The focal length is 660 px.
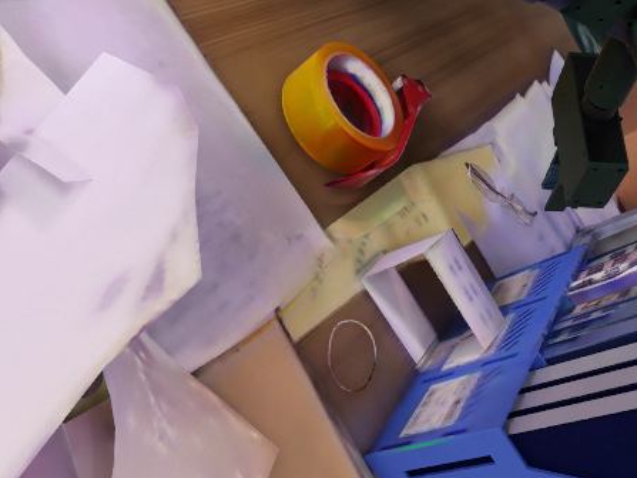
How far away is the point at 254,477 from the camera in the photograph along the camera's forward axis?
1.450 feet

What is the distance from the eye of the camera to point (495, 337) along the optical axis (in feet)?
1.91

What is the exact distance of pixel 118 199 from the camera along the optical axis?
32.3cm

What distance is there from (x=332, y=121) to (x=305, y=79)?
48 mm

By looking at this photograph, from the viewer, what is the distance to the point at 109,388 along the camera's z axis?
1.242 feet

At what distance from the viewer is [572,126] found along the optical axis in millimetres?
679

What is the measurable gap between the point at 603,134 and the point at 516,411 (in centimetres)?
32.1

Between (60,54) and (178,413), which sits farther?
(60,54)

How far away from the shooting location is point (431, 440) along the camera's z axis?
0.49 meters

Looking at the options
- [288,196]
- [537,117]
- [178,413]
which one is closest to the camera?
[178,413]

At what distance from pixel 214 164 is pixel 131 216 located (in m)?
0.24

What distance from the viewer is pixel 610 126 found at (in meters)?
0.65

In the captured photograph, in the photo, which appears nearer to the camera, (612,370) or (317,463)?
(612,370)

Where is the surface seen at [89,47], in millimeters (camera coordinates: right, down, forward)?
(-166, -138, 527)

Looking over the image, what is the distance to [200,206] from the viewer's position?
1.746 feet

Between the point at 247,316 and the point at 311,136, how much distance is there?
0.19 meters

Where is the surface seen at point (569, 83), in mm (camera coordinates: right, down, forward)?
(269, -167, 697)
